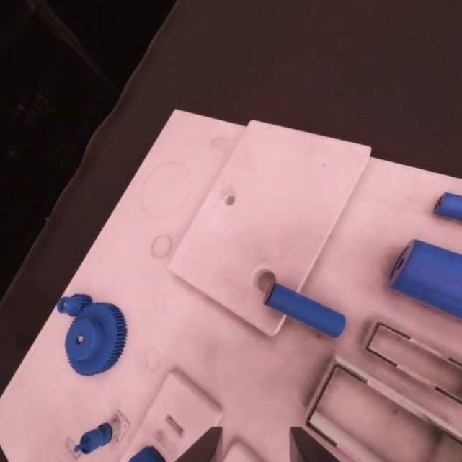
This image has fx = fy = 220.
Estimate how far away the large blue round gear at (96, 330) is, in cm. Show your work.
Actual size ≈ 6.1 cm
Edges: (96, 302), (96, 373)
Size in the image = 373 − 302 = 71 px
Depth = focal length × actual size ÷ size in the image = 220 × 6.1 ÷ 71 = 18.9 cm
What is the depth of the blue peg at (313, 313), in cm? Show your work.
Actual size ≈ 5.2 cm
Edges: (266, 291), (344, 328)
Size in the image = √((344 − 266)² + (328 − 291)²) = 86 px
Depth = focal length × actual size ÷ size in the image = 220 × 5.2 ÷ 86 = 13.3 cm
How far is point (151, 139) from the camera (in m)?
0.261
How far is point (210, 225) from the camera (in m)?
0.183
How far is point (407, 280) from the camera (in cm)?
11.8
